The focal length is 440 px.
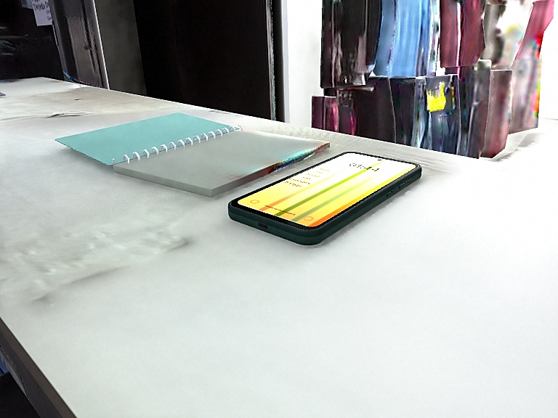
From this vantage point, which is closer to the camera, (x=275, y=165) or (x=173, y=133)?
(x=275, y=165)

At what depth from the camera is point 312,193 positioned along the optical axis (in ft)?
1.084

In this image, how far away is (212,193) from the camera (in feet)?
1.154

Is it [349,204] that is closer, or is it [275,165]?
[349,204]

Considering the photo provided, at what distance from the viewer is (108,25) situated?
191.6cm

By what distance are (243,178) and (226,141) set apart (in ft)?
0.392

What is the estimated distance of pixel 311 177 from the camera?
14.30 inches

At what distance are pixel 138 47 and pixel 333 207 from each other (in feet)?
6.597

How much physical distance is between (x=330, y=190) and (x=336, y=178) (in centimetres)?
2.8

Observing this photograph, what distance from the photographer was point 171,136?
504 millimetres

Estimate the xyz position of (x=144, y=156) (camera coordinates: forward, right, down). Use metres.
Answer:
(0.438, -0.134, -0.052)

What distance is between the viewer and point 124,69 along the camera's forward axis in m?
2.020

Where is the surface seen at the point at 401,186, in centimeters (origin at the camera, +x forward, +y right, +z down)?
(35.3, 9.8, -1.8)

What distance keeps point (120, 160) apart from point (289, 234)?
228mm

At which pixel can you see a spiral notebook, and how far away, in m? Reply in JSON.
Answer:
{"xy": [150, 147], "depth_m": 0.466}

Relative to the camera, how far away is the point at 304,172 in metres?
0.375

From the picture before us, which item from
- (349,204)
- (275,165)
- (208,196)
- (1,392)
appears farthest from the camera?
(1,392)

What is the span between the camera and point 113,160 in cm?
41.8

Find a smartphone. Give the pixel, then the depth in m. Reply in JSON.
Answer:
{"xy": [293, 202], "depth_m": 0.315}
